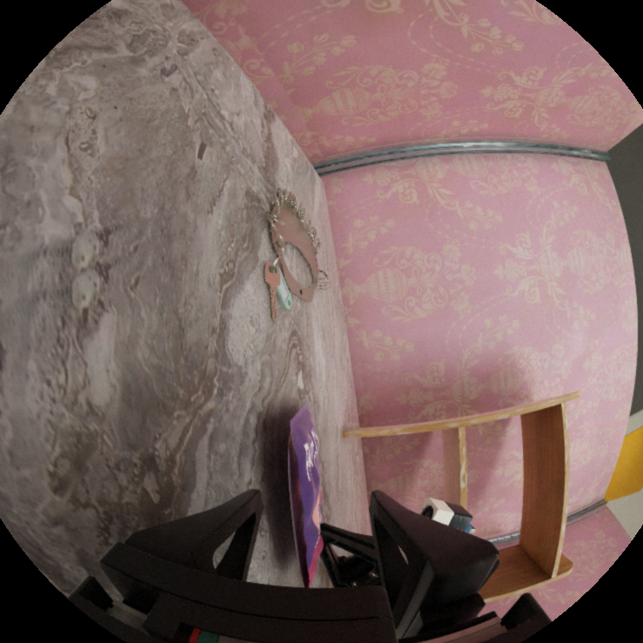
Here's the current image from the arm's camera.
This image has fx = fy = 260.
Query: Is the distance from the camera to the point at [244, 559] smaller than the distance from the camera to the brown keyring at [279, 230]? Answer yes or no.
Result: yes
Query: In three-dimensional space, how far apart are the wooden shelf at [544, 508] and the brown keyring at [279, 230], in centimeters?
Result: 69.7 centimeters
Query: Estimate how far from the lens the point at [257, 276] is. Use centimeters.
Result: 22.1 centimeters
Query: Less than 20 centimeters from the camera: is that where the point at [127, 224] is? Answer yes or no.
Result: yes
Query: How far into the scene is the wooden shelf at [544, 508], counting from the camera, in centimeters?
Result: 29.8 centimeters
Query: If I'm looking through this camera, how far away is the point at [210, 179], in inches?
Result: 6.3 inches
